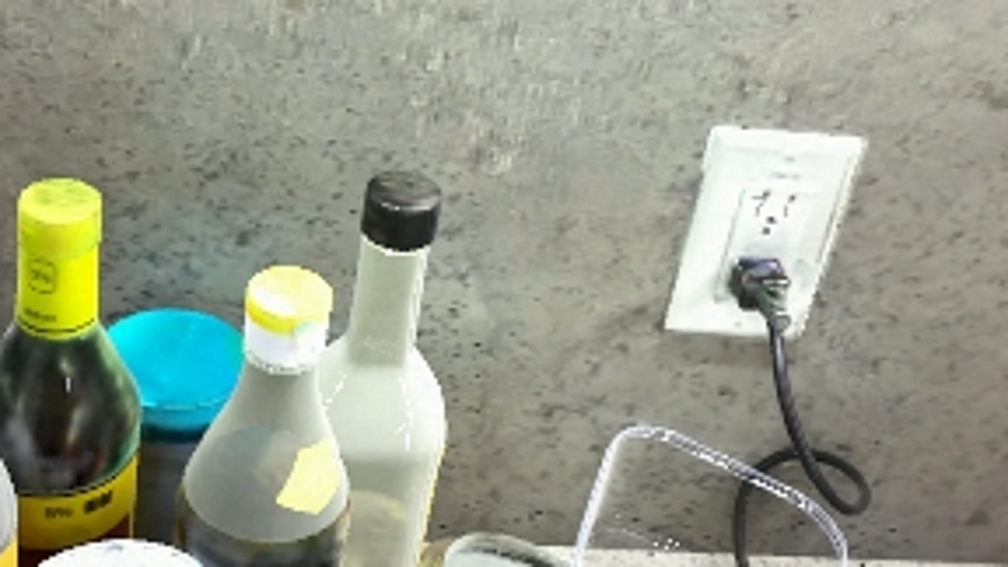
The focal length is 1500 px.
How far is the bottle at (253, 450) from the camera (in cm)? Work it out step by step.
True size ≈ 5.3 cm
Edge pixels: (200, 446), (339, 457)
Size in pixels = √((339 - 200)² + (457 - 446)²) = 139 px
Depth = focal length · true size / size in pixels = 1500 · 5.3 / 139 = 57.2 cm
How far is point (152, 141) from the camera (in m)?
0.657
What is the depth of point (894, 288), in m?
0.733
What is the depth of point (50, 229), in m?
0.542
